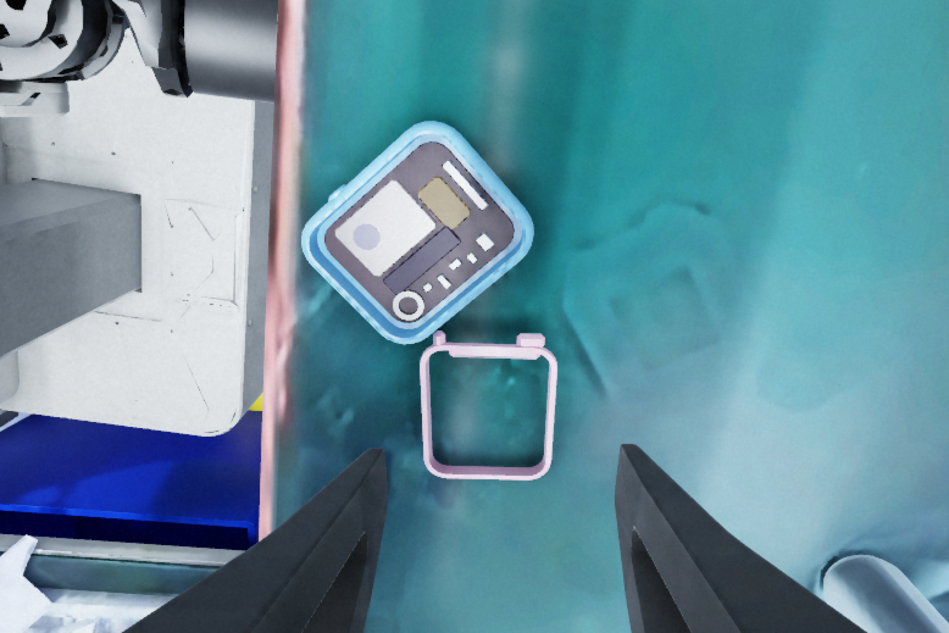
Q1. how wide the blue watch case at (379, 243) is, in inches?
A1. My estimate is 1.8 in.

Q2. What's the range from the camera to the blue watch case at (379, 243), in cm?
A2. The blue watch case at (379, 243) sits about 12.8 cm away.

